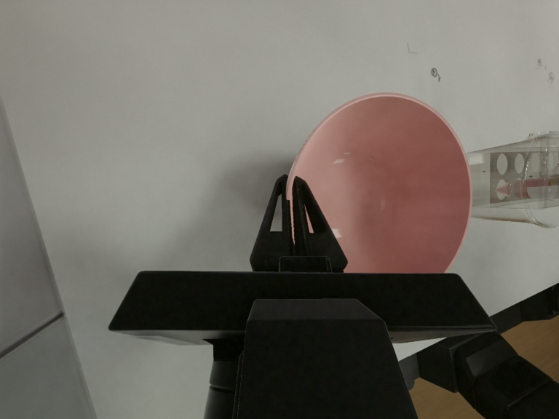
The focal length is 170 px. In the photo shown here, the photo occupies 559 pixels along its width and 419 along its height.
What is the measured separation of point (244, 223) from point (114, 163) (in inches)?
5.20

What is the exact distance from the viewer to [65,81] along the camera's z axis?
0.477 ft

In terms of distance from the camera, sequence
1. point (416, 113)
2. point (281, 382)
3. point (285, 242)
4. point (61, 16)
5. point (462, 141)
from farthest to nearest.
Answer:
point (462, 141), point (61, 16), point (416, 113), point (285, 242), point (281, 382)

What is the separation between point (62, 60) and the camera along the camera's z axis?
0.144 metres

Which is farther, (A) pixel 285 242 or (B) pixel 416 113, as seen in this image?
(B) pixel 416 113

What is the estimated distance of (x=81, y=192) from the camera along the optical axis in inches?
5.99

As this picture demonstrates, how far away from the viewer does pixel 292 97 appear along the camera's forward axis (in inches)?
7.56

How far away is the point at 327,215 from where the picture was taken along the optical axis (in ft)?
0.593

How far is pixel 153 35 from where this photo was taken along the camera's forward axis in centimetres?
15.9

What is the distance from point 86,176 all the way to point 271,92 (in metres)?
0.195

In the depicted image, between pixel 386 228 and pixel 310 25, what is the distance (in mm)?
242

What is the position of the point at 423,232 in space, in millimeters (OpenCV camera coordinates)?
(131, 21, 153)

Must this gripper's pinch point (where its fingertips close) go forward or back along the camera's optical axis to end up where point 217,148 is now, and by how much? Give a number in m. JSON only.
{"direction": "forward", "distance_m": 0.053}

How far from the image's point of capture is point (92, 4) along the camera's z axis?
147 millimetres

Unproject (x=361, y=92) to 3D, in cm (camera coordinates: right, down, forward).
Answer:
(10.3, -14.7, 21.2)

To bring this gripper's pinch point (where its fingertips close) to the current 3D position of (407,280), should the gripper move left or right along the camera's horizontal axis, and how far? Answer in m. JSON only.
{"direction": "right", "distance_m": 0.034}

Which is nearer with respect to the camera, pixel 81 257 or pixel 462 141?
pixel 81 257

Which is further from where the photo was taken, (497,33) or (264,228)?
(497,33)

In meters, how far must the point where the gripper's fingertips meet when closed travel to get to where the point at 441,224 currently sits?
0.138

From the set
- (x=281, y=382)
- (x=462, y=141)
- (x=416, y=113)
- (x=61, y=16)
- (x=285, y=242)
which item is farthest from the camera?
(x=462, y=141)

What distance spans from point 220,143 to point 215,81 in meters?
0.062

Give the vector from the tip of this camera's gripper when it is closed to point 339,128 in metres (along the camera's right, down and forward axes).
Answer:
(0.041, -0.044, 0.009)

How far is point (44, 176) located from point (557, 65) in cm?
74.5

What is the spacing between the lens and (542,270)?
32.2cm

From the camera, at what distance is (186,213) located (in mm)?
173

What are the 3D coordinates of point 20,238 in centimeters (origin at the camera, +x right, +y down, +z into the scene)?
(-20.4, 2.3, 13.3)
